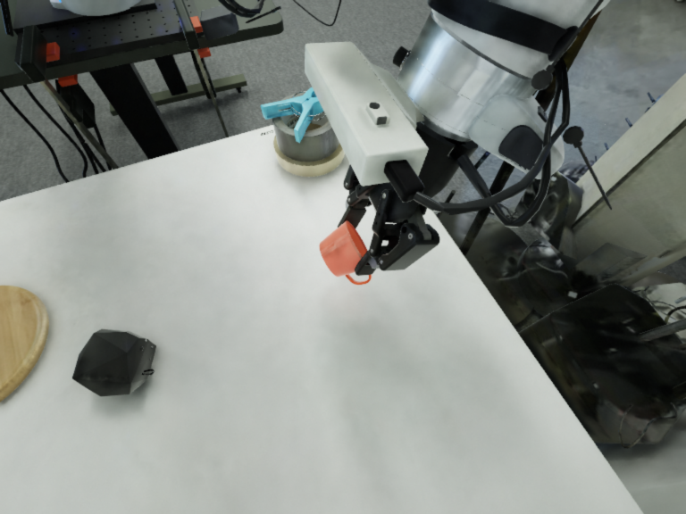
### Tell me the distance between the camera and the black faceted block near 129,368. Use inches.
13.3 inches, roughly.

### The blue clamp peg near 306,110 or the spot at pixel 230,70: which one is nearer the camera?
The blue clamp peg near 306,110 is nearer the lens.

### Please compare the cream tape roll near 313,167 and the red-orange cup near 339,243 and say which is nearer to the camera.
That would be the red-orange cup.

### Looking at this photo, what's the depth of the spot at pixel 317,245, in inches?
The camera is 18.4 inches from the spot at pixel 317,245.

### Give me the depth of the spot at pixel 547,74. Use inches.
It's roughly 7.3 inches from the lens.

